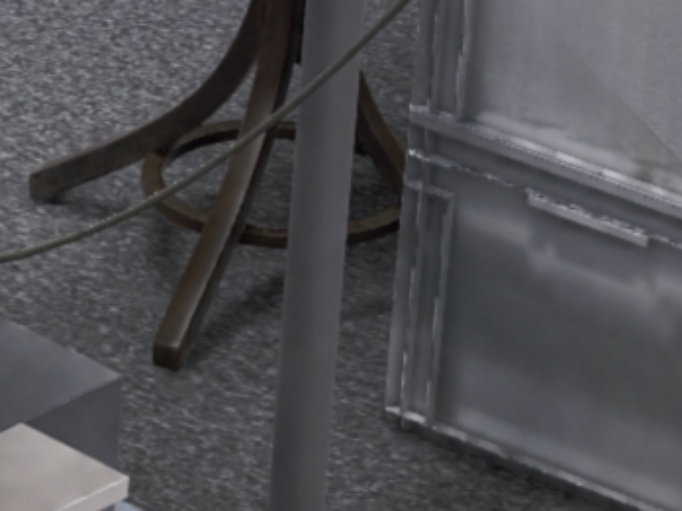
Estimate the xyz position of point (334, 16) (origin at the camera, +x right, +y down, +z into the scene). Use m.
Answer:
(-0.005, -0.185, 3.749)

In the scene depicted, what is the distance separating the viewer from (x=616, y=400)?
4.30 meters

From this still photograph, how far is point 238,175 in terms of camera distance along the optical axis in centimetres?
459.3

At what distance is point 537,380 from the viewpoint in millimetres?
4346

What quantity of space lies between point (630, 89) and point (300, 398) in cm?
47.3

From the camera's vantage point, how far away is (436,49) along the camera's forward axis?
4.27 meters

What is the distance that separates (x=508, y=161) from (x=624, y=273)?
0.474 feet

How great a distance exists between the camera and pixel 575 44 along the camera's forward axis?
4195 millimetres

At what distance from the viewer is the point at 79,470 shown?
389.3 centimetres

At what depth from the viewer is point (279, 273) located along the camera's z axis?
4.73 m

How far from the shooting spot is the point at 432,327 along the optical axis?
439.7 centimetres

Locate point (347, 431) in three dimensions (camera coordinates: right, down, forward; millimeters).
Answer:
(6, 162, 4446)

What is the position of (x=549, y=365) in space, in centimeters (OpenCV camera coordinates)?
(18.7, 9.8, 433.2)

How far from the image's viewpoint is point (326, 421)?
3.92m
